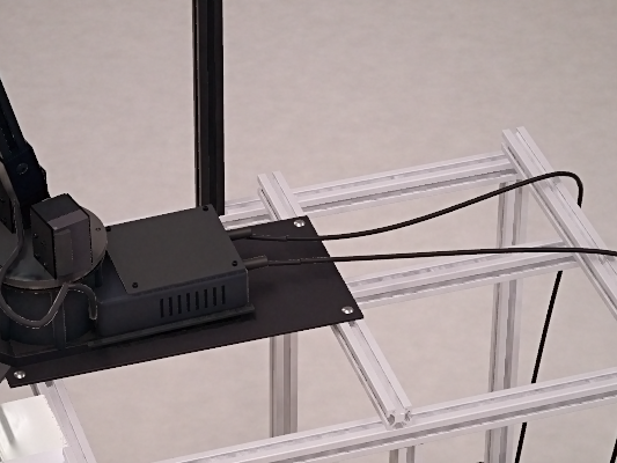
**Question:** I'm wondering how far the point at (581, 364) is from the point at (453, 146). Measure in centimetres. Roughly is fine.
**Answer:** 45 cm.

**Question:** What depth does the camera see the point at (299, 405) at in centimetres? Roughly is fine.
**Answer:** 334 cm.

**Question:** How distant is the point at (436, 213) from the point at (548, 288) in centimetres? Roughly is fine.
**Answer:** 112 cm.

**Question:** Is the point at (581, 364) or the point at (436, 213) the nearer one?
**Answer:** The point at (436, 213).

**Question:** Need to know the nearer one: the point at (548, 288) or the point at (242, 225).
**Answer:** The point at (242, 225).

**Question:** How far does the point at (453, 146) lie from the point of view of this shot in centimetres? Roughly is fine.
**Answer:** 375 cm.

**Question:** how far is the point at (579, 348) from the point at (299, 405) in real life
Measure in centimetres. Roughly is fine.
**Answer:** 34 cm.

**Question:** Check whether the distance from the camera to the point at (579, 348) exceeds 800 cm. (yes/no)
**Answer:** No.

